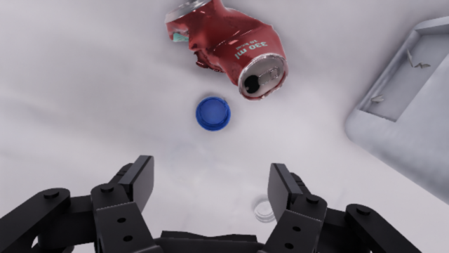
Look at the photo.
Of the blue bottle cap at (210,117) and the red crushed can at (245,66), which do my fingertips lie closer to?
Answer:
red crushed can
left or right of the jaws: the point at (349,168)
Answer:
right
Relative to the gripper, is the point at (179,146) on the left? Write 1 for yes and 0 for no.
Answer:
1
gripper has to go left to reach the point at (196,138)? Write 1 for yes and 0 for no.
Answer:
1
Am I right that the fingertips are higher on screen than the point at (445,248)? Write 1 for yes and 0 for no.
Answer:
1
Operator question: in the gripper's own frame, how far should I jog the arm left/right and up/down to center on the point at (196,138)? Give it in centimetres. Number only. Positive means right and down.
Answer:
[-2.2, 3.0]
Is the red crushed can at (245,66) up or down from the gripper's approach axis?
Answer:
up
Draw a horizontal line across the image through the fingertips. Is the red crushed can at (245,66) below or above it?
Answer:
above
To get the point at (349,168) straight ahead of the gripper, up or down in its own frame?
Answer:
down
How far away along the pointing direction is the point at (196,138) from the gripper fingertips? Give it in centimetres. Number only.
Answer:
16.4
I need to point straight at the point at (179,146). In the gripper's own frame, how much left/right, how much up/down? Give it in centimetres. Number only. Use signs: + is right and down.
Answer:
[-4.4, 4.0]
